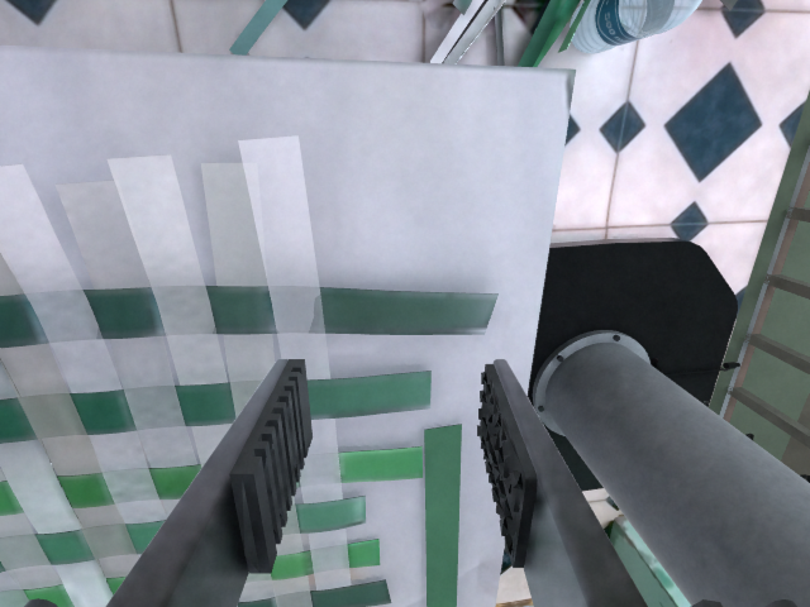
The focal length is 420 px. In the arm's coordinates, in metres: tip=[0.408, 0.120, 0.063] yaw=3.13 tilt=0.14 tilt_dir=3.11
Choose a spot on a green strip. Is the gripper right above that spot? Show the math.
Green strip: at (447, 506)
Spot straight below the gripper: (375, 316)
Gap right in the image ≈ 0.033 m
Gap up in the image ≈ -0.108 m
Image right, in the arm's axes = (cos(yaw), sin(yaw)) = (cos(3.13), sin(3.13)) = (-1.000, 0.012)
Image up, in the arm's axes = (-sin(yaw), cos(yaw)) = (-0.012, -1.000)
Move = gap right × image right + gap up × image up = 0.033 × (-1.000, 0.012) + (-0.108) × (-0.012, -1.000) = (-0.032, 0.108) m
Target = tip + move = (0.408, 0.120) + (-0.032, 0.108) = (0.376, 0.228) m
Length of the move = √((-0.032)² + 0.108²) = 0.113 m
Lined up (within 0.02 m)? 0.113 ≥ 0.02, so no
